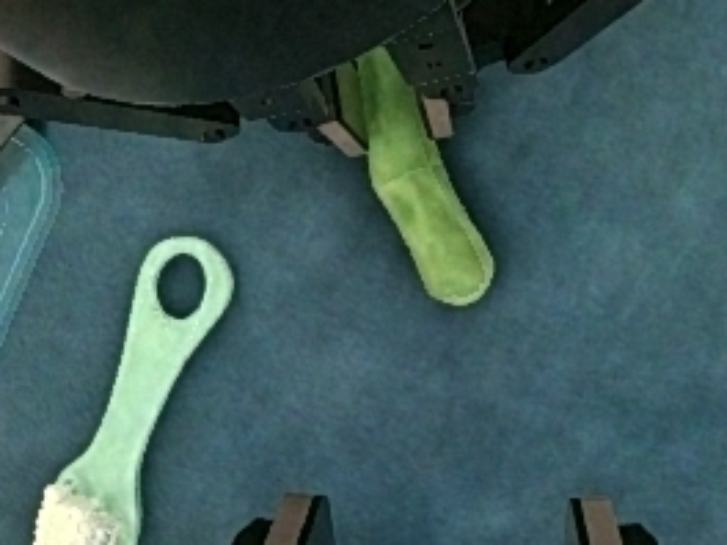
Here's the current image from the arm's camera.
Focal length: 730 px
Prompt: How much distance lies between the point at [114, 161] and the point at [75, 458], point to point, in centimeters? Round it. Write numbers in words.
Response: Ten centimetres

Prompt: Quick one: depth of the point at [552, 383], in centimeters? Round it. Write numbers in words.
Response: Twenty centimetres

Prompt: Which is closer to the camera if you compare the point at [631, 155] and the point at [312, 119]?
Response: The point at [312, 119]

Prompt: Find the distance between the point at [631, 155] and the point at [552, 383]. (Unit: centimeters) Round it. Write numbers in words.
Response: Seven centimetres

Prompt: How far does the camera sit from the point at [75, 458], in centimeters? Round it. Write numbers in words.
Response: Twenty-three centimetres

